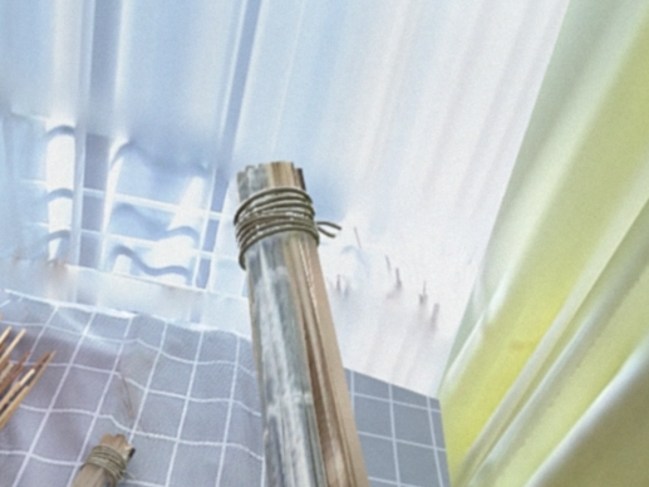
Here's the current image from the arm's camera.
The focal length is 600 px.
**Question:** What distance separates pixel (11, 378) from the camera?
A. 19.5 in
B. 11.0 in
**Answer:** A.

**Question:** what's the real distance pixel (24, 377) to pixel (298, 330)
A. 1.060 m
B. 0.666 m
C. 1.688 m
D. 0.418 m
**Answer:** D.

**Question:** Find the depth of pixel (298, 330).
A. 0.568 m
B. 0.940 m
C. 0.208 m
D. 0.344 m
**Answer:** C.

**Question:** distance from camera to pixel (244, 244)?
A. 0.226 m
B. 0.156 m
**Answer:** A.

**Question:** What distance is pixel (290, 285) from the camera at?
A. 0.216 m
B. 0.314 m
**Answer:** A.

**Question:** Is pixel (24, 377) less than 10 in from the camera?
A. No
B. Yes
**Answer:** A.

